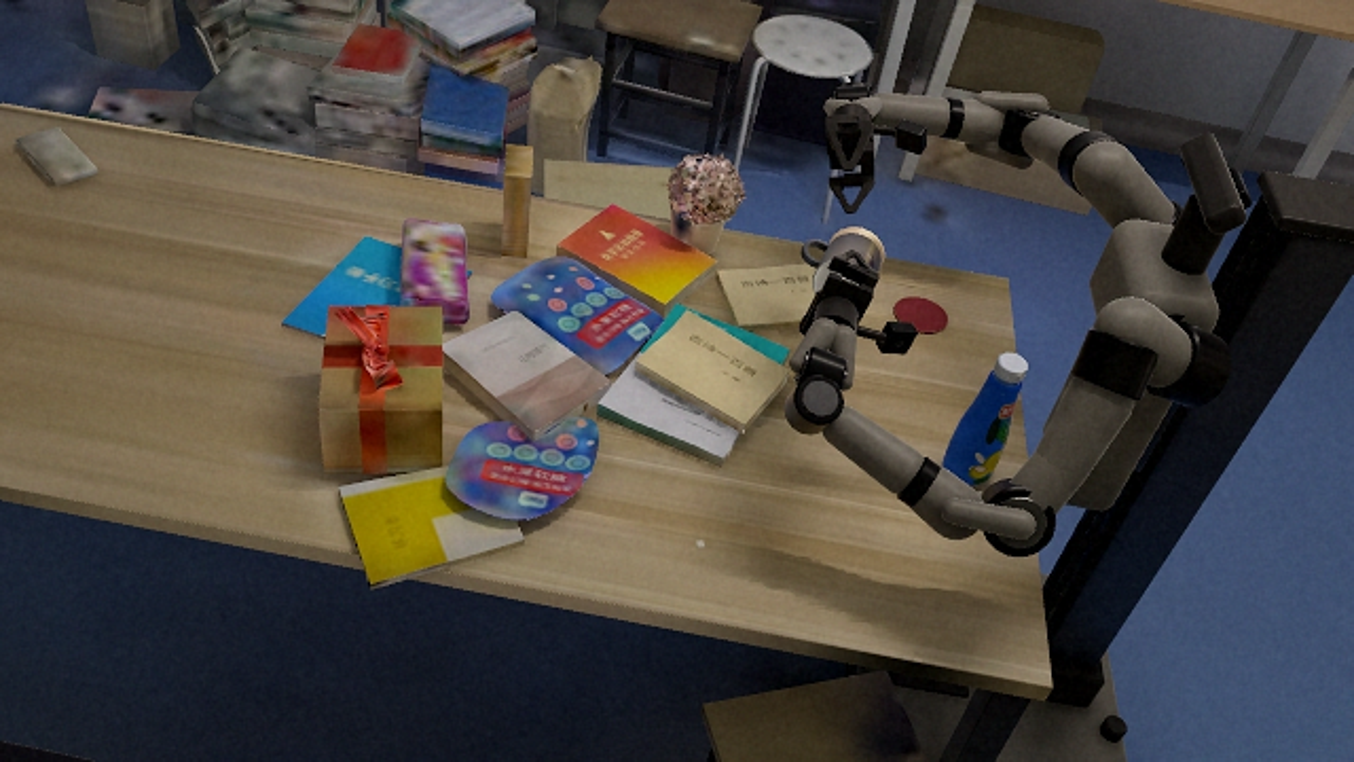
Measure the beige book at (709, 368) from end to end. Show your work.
True span ≈ 19.7 cm
Edge pixels: (659, 338), (769, 404)
Span in pixels = √((769 − 659)² + (404 − 338)²) = 128 px
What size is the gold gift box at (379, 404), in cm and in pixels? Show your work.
True span ≈ 23.9 cm
Edge pixels: (379, 304), (379, 473)
Span in pixels = 473 − 304 = 169 px
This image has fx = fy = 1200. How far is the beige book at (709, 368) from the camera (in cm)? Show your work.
Depth = focal length × true span ÷ span in pixels = 1200 × 19.7 ÷ 128 = 184.7 cm
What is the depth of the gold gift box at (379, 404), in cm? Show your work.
Depth = focal length × true span ÷ span in pixels = 1200 × 23.9 ÷ 169 = 169.7 cm
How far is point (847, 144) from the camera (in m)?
1.772
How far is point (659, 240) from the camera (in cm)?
203.2
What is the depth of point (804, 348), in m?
1.545
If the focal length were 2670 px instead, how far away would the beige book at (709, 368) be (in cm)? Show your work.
Depth = focal length × true span ÷ span in pixels = 2670 × 19.7 ÷ 128 = 410.9 cm
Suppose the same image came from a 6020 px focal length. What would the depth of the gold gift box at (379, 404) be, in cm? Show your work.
Depth = focal length × true span ÷ span in pixels = 6020 × 23.9 ÷ 169 = 851.3 cm
